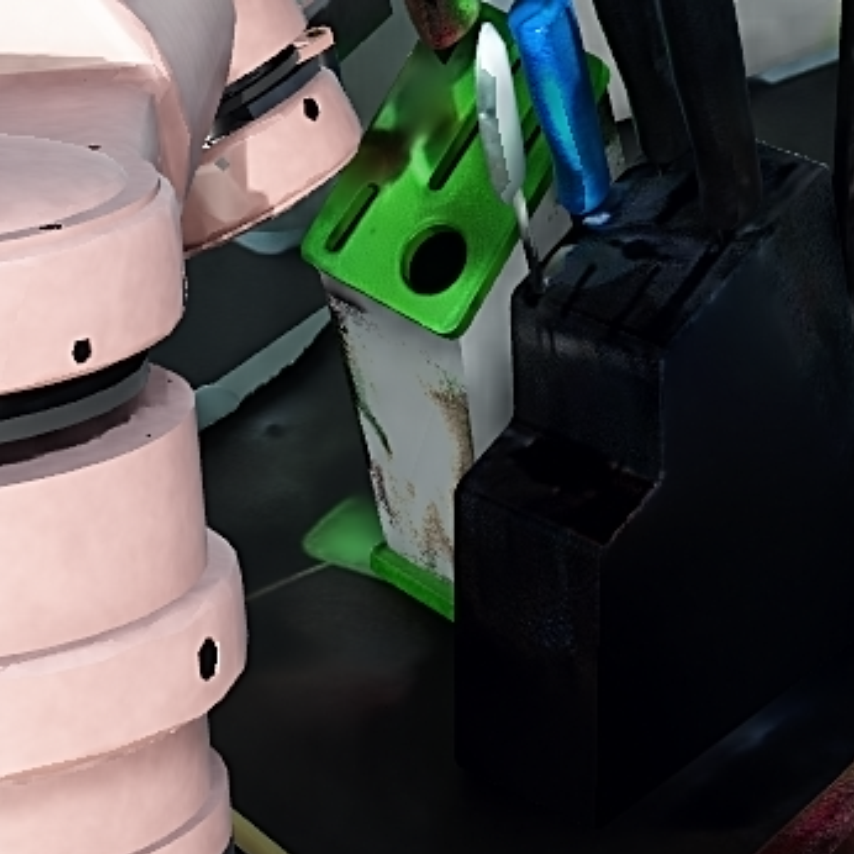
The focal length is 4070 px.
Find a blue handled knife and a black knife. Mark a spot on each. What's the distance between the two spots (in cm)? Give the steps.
Blue handled knife: pixel (559, 87), depth ≈ 126.1 cm
Black knife: pixel (721, 67), depth ≈ 124.9 cm
Offset across the image ≈ 5.0 cm
Depth offset = 126.1 - 124.9 = 1.2 cm
Distance = √(offset across the image² + depth offset²) = √(5.0² + 1.2²) = 5.1 cm
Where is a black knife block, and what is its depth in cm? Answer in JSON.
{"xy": [581, 672], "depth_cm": 131.6}
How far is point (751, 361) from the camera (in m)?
1.321
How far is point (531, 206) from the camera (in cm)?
135.8
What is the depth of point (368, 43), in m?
1.673
